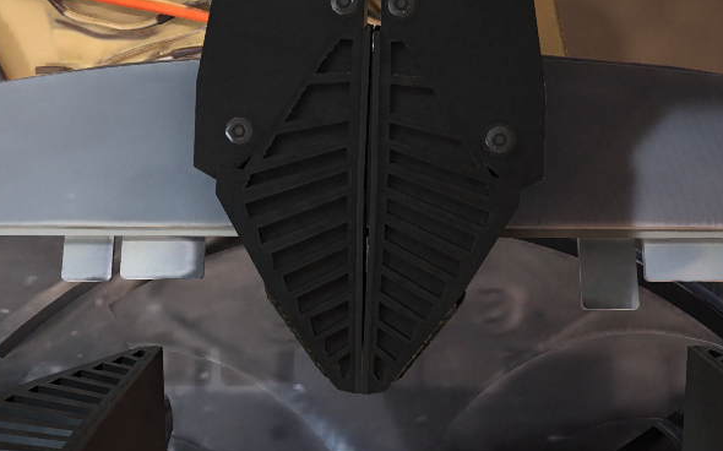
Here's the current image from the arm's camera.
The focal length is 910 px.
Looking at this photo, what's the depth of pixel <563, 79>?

19.6cm

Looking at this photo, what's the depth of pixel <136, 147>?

19.1cm

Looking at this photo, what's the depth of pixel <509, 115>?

15.2cm

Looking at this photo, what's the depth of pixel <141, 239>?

18.9cm

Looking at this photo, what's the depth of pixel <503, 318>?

21.9cm

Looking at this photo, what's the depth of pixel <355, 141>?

15.3cm

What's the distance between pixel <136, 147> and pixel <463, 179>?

7.5cm

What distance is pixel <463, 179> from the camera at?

15.5cm

